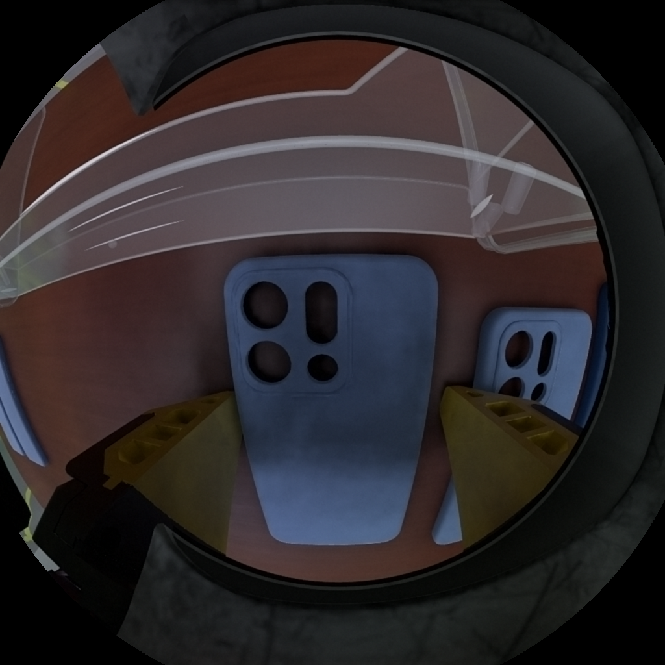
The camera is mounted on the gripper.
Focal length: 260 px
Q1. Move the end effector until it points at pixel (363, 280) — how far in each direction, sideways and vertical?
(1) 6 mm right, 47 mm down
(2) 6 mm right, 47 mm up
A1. 2

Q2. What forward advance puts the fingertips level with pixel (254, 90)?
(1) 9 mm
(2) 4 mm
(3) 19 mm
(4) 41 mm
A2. 4

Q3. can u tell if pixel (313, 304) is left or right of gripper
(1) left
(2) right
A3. 1

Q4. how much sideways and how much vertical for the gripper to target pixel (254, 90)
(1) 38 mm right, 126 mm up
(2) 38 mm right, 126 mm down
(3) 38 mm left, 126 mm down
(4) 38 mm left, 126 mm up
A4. 4

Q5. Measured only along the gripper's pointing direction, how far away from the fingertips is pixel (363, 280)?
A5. 6 mm

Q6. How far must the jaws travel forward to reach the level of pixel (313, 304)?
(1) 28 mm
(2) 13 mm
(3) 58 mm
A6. 2

